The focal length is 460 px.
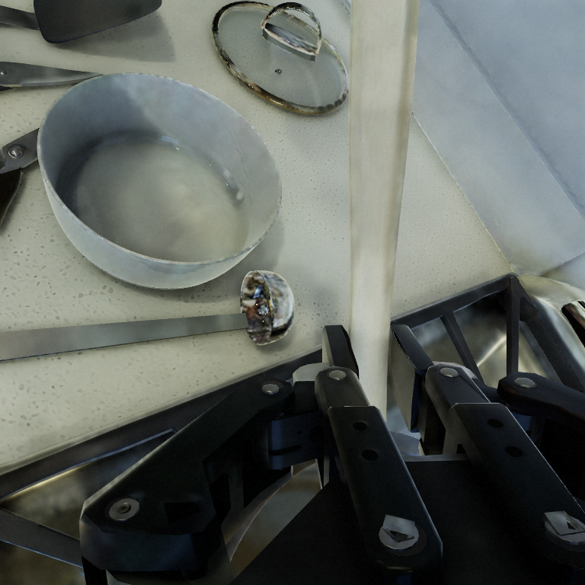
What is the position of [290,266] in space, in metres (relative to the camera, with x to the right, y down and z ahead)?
(-0.002, -0.025, 0.428)

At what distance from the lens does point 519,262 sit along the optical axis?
0.56 meters

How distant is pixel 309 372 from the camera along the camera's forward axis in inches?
5.38

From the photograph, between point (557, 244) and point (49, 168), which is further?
point (557, 244)

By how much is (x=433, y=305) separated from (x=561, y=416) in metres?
0.32

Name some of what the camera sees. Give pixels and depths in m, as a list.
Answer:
- glass pot lid [282,73]: 0.519 m
- grey round container [206,199]: 0.414 m
- steel ladle [275,319]: 0.332 m

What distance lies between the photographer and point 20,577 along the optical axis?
0.826ft

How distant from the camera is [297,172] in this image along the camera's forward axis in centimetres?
48.8

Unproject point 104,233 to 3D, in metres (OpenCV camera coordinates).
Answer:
(-0.147, -0.046, 0.358)

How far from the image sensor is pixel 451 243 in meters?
0.54

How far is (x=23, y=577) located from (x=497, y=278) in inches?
20.29

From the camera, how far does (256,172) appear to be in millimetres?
401

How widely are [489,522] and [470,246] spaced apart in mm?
522

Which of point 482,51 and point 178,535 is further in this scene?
point 482,51

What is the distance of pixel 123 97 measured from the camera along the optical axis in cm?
37.1

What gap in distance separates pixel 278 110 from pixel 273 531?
1.411 feet

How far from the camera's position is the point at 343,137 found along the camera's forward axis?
0.55 metres

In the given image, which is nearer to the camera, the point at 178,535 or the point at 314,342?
the point at 178,535
